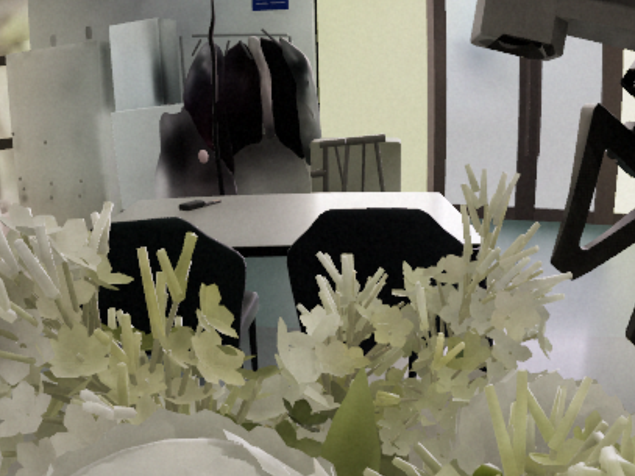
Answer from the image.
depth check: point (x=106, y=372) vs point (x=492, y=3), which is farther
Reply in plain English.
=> Between point (x=106, y=372) and point (x=492, y=3), the one lying at greater depth is point (x=492, y=3).
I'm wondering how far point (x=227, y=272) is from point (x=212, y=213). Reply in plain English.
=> Taking depth into account, point (x=212, y=213) and point (x=227, y=272) are 0.526 m apart.
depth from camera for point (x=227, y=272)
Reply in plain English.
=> The depth of point (x=227, y=272) is 1.519 m.
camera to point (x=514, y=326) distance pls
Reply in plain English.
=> The distance from the camera to point (x=514, y=326) is 0.114 m.
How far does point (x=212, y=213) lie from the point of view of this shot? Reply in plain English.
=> The camera sees point (x=212, y=213) at a depth of 2.001 m.
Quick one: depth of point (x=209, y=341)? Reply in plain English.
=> From the lens, point (x=209, y=341) is about 0.091 m away.
